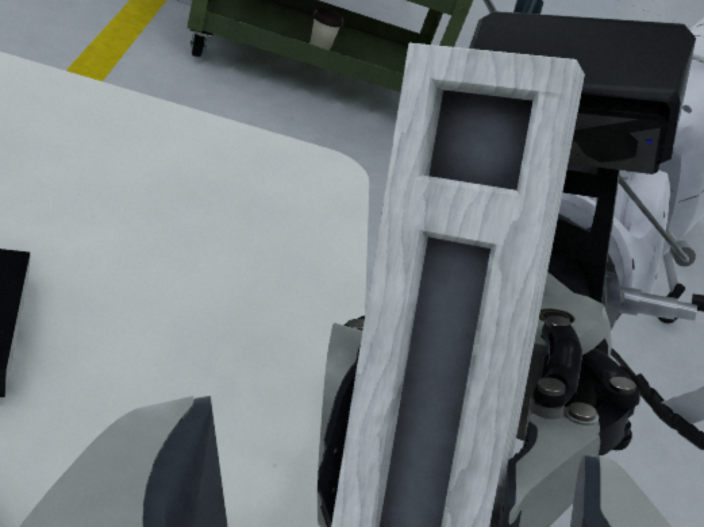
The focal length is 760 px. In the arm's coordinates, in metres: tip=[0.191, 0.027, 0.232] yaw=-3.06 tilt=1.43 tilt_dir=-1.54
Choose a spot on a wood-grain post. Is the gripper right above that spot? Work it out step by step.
Wood-grain post: at (464, 357)
Spot straight below the gripper: below the picture
Error right in the picture ≈ 0.030 m
Error up in the picture ≈ 0.061 m
Picture right, in the arm's axes = (cos(yaw), sin(yaw)) = (cos(-3.06), sin(-3.06)) = (-0.997, -0.082)
Picture up, in the arm's axes = (-sin(yaw), cos(yaw)) = (0.082, -0.997)
Move = error right * picture right + error up * picture up = 0.030 * (-0.997, -0.082) + 0.061 * (0.082, -0.997) = (-0.025, -0.063) m
Goal = tip + move = (0.191, 0.027) + (-0.025, -0.063) = (0.166, -0.036) m
Distance to move = sqrt((-0.025)^2 + (-0.063)^2) = 0.068 m
Lined up (within 0.02 m)? 0.068 >= 0.02, so no
